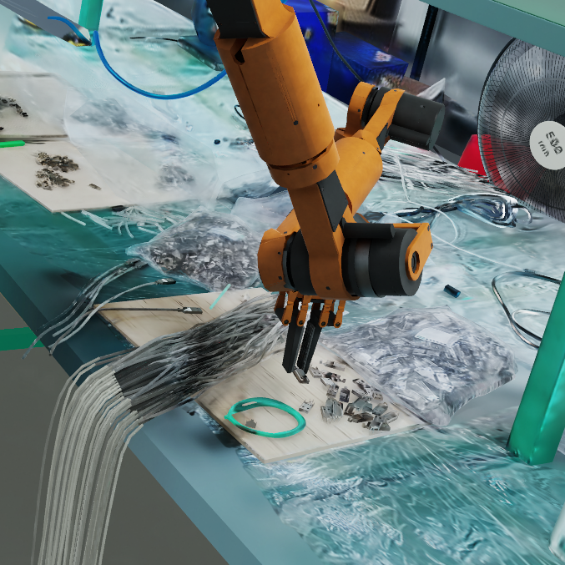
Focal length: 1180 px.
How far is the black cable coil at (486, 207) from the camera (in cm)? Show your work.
Actual span ~ 16.4 cm
Edge pixels: (450, 198), (532, 219)
Apparent span = sqrt((532 - 450)**2 + (219 - 198)**2) = 85 px
Distance from the camera = focal length * actual span / apparent span = 1180 * 16.4 / 85 = 227.7 cm
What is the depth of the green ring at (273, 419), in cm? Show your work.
Actual span ~ 9.3 cm
Edge pixels: (230, 408), (305, 427)
Apparent span = sqrt((305 - 230)**2 + (427 - 408)**2) = 77 px
Distance from the camera = focal length * actual span / apparent span = 1180 * 9.3 / 77 = 142.5 cm
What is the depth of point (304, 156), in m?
0.955
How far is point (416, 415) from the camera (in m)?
1.520
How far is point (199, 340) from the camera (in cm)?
154.2
